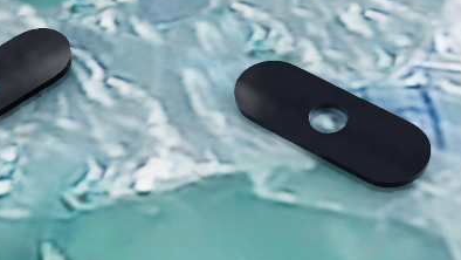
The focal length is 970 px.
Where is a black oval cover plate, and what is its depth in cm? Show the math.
Position in the image: (277, 88)
Edges: (238, 77), (425, 170)
Size in pixels = sqrt((425 - 238)**2 + (170 - 77)**2) = 209 px
Real size ~ 4.3 cm
Depth = focal length * real size / size in pixels = 970 * 4.3 / 209 = 20.0 cm
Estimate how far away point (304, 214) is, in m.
0.18
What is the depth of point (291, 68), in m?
0.20
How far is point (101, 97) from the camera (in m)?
0.20
